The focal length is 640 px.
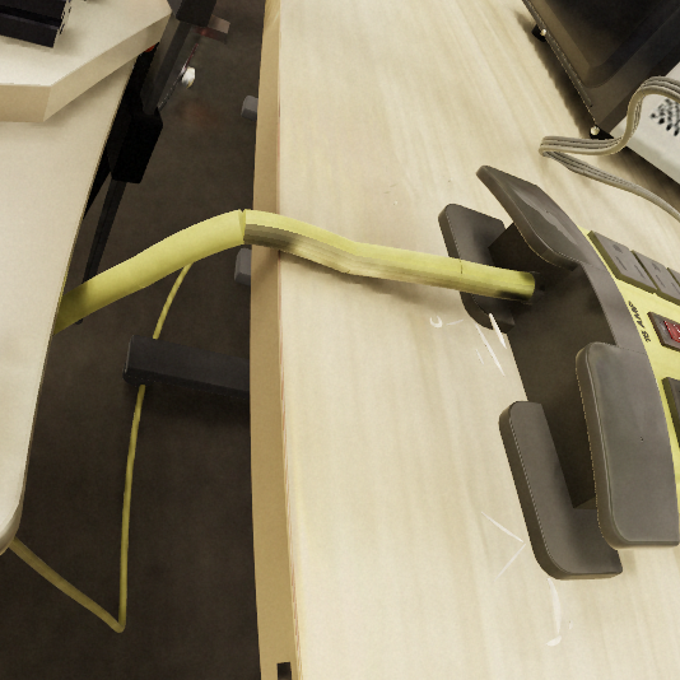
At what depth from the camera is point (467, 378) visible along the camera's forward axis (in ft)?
0.714

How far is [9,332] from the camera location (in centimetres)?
16.4

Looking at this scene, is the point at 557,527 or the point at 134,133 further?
the point at 134,133

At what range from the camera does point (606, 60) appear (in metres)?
0.414

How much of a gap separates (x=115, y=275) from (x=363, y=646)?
0.142 meters

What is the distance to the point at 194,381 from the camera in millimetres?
1045

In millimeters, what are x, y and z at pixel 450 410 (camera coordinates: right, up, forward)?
(35, -23, 204)

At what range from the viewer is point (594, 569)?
18.5 cm

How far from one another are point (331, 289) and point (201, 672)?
0.836 m

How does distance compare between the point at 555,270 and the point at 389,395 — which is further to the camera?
the point at 555,270

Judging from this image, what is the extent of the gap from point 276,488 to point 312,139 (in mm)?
155

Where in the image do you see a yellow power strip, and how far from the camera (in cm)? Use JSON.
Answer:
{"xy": [658, 406], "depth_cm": 19.0}

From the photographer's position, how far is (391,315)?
0.218 meters

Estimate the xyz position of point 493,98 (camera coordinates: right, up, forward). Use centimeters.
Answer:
(9.8, 16.1, 39.7)

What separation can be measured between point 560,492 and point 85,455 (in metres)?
0.916

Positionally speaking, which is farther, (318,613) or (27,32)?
(27,32)

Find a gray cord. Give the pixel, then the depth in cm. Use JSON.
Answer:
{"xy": [560, 144], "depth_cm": 34.4}

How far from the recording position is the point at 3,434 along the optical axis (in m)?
0.147

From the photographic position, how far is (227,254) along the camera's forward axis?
1376 millimetres
